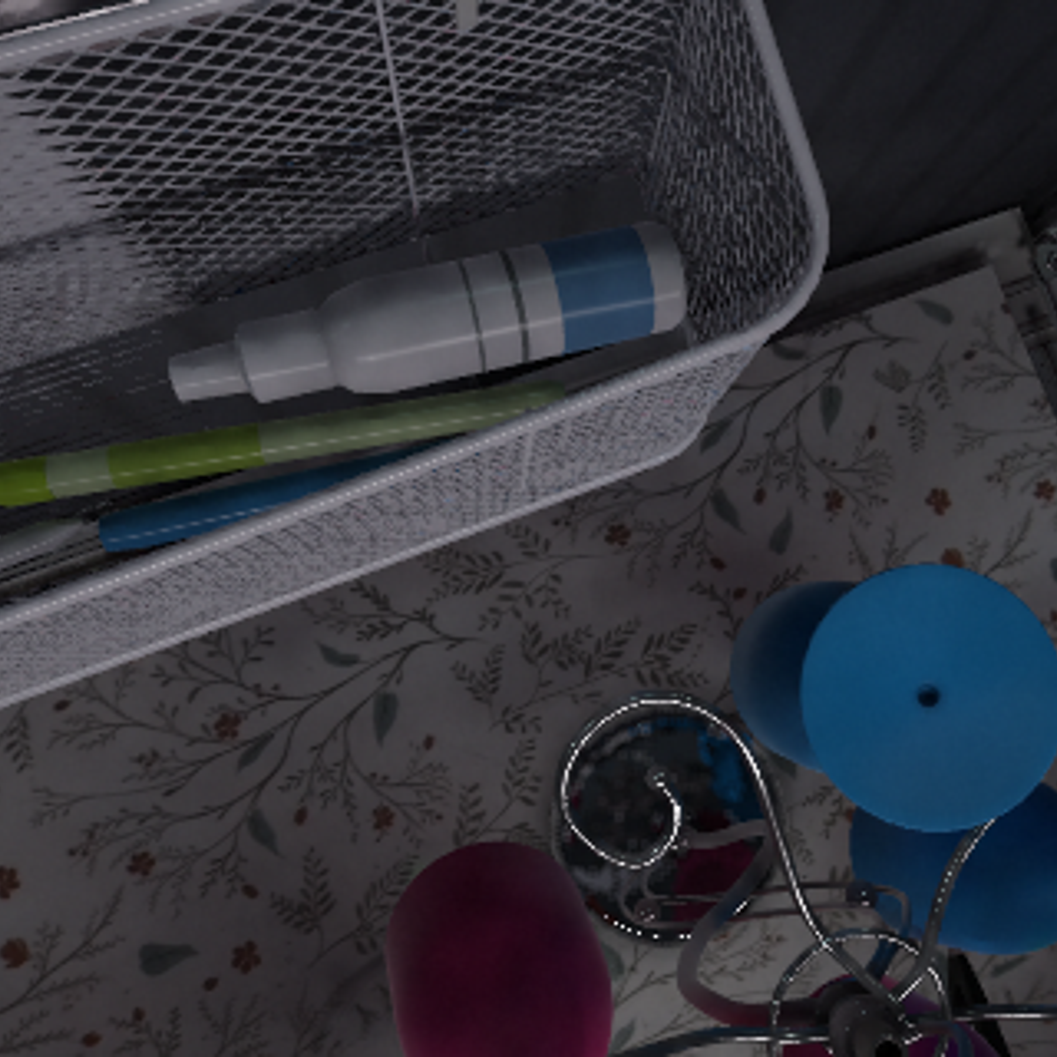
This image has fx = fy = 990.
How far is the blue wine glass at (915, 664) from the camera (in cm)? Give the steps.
Actual size ≈ 7.4 cm
Edge pixels: (836, 789), (976, 571)
Size in the image = √((976 - 836)² + (789 - 571)²) = 259 px
Distance = focal length · actual size / size in the image = 990 · 7.4 / 259 = 28.3 cm
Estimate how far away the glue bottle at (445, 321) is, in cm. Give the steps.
Actual size ≈ 12.6 cm
Edge pixels: (172, 378), (683, 272)
Size in the image = √((683 - 172)² + (378 - 272)²) = 522 px
Distance = focal length · actual size / size in the image = 990 · 12.6 / 522 = 23.9 cm
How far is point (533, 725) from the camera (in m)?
0.609
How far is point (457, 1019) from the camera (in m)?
0.320
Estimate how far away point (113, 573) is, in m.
0.165
